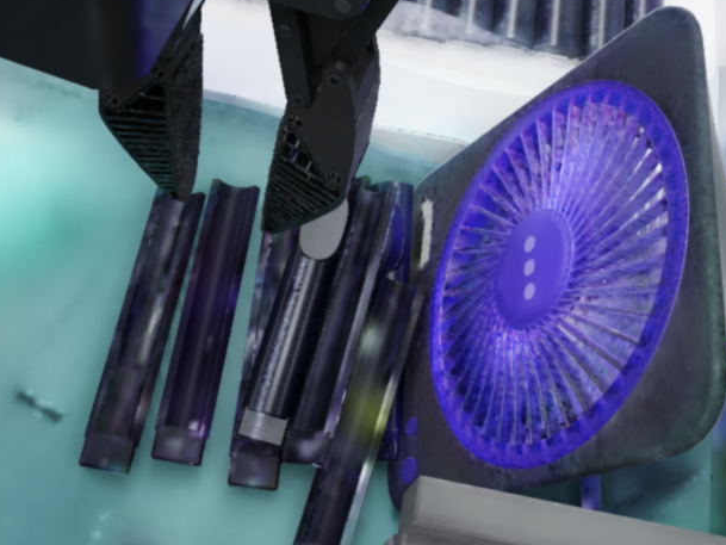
[request] How far is the long dark bar at (211, 330) beyond the spot at (509, 274) as seen from the camera? Round it. Write numbers in words.
[reply] six centimetres
[request] I'd like the distance from the camera to the purple desk fan at (628, 245). Round it. Write numbers in words.
[reply] thirty-three centimetres
[request] What's the distance from my viewpoint to the spot at (398, 290)? Round it. Write numbers in words.
[reply] forty-four centimetres
[request] Which is closest to the camera between the spot at (255, 475) and the spot at (539, 6)?
[reply] the spot at (255, 475)
[request] Depth-wise, which is further back, the spot at (699, 210) or the spot at (162, 167)?
[reply] the spot at (162, 167)
